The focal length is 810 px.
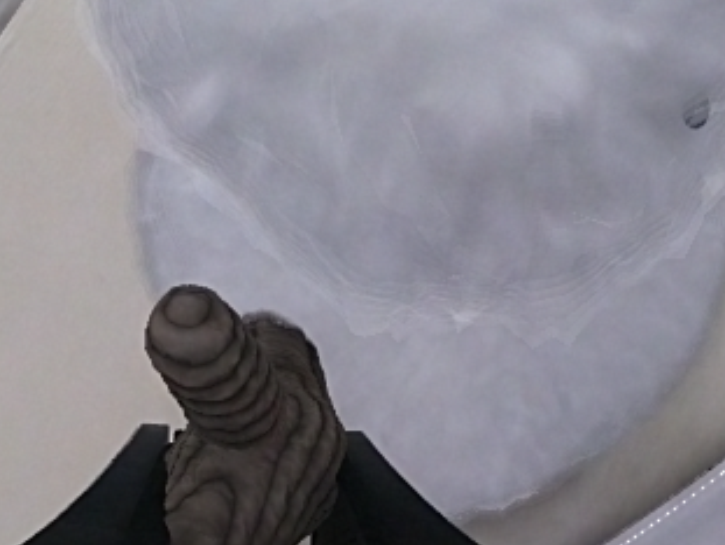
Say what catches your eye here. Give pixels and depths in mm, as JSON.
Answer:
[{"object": "plush snowman", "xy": [502, 71], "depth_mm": 61}]

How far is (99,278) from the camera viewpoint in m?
0.263

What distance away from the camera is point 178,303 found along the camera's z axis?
80mm

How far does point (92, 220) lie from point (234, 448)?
196 millimetres

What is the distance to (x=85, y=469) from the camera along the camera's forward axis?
0.249 meters

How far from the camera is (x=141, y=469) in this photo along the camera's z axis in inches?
3.78

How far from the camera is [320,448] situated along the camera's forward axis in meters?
0.101

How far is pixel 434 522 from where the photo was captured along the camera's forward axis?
89 mm

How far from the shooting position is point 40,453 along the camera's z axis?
253mm

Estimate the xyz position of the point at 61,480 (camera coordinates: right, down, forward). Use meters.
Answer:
(-0.097, 0.071, 0.250)

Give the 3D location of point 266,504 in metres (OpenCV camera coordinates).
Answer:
(-0.011, 0.027, 0.092)

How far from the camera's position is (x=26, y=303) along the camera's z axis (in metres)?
0.266
